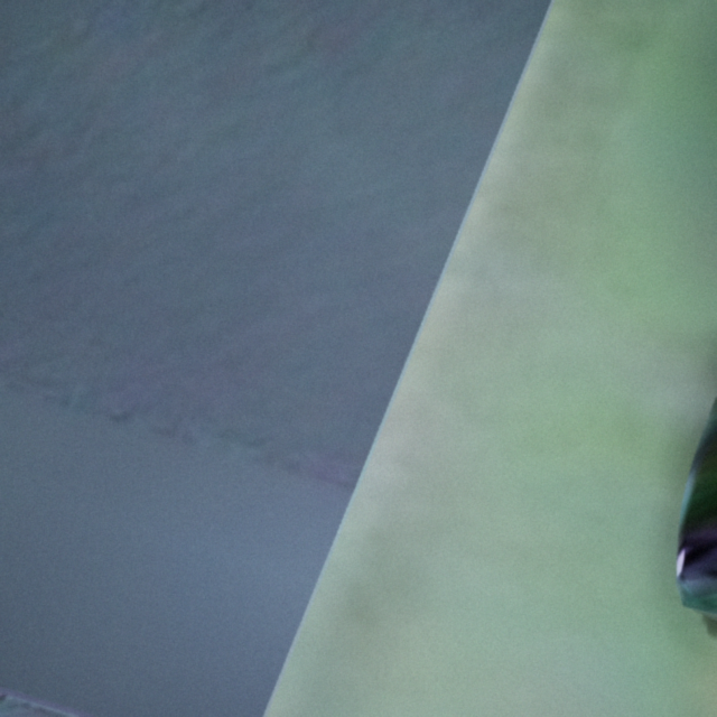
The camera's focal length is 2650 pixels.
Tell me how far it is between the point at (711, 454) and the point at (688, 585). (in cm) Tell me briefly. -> The point at (688, 585) lies at a distance from the point at (711, 454) of about 2.5 centimeters.
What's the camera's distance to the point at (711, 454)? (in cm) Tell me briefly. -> From the lens, the point at (711, 454) is about 46.6 centimeters away.
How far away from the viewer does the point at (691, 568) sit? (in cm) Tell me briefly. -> Along the camera's viewing axis, the point at (691, 568) is 45.4 centimeters out.
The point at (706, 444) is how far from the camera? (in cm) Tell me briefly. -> From where the picture was taken, the point at (706, 444) is about 47.0 centimeters away.
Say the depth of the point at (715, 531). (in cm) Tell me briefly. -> The point at (715, 531) is at a depth of 45.5 centimeters.
